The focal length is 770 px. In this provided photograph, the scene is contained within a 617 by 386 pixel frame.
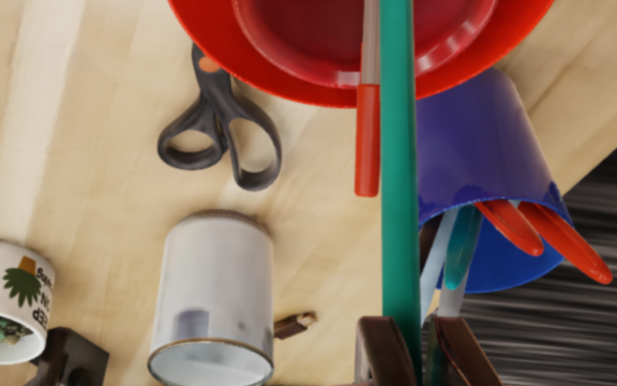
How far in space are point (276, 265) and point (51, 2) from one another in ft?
0.836

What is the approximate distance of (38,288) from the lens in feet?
1.692

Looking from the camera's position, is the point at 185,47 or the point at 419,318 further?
the point at 185,47

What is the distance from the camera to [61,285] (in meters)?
0.566

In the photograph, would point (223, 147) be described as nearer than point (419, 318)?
No

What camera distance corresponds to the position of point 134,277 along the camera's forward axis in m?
0.559

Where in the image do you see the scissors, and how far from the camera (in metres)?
(232,101), 0.394 metres

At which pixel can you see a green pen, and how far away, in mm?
(395, 136), 183 mm

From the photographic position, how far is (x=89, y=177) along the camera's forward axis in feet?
1.530

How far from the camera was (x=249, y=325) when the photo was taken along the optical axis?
445 millimetres

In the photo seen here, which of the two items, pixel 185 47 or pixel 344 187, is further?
pixel 344 187

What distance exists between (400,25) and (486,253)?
235 millimetres

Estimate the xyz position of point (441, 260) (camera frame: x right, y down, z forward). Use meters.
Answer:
(0.066, 0.033, 0.379)

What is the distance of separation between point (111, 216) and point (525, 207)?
0.271 meters

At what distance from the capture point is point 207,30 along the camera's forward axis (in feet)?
0.931

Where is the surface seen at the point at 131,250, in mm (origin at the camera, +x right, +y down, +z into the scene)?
(-123, 40, 531)

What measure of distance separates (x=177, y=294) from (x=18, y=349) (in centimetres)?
16.4

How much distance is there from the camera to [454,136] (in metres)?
0.361

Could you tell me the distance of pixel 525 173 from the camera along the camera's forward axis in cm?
34.3
